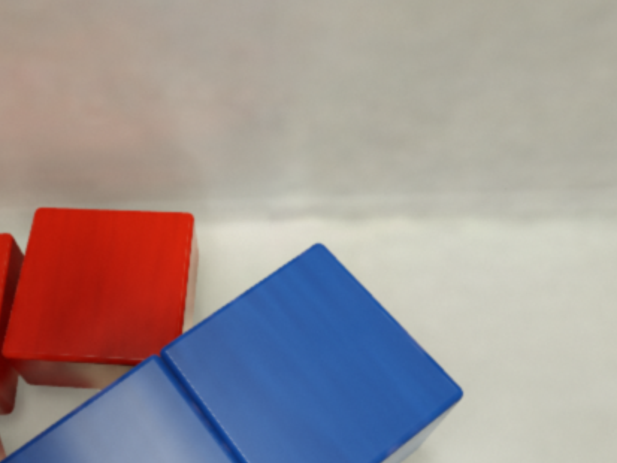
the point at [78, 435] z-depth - 9.1 centimeters.
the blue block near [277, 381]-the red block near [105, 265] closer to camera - The blue block.
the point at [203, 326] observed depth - 10.1 centimeters.
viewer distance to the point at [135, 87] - 12.2 centimeters.
